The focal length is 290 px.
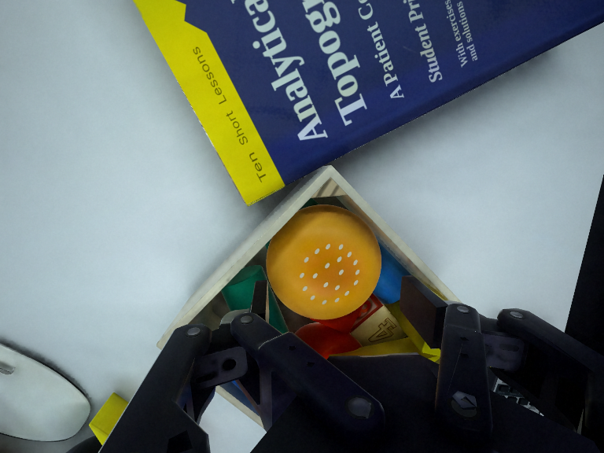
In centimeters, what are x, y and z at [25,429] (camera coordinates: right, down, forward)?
(-20.3, 14.9, 21.2)

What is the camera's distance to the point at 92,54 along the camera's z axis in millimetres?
180

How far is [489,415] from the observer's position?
66mm

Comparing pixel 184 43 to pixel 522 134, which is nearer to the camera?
pixel 184 43

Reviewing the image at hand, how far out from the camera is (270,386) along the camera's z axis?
9.0cm

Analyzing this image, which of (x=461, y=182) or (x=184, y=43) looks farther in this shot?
(x=461, y=182)

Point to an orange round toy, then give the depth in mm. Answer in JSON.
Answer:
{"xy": [322, 252], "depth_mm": 161}

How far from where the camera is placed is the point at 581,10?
158mm

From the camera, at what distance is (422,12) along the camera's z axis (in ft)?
0.490

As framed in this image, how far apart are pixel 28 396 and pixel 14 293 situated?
78mm

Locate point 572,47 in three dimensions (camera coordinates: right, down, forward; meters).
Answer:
(0.192, -0.127, 0.205)

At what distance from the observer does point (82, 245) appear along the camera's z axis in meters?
0.199

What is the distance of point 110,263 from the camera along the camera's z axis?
203 mm

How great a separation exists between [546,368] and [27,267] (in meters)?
0.290

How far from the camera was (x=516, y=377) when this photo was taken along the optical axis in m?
0.112

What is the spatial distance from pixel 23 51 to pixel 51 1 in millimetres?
35

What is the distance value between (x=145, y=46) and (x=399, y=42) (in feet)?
0.504

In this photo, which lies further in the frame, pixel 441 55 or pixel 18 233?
pixel 18 233
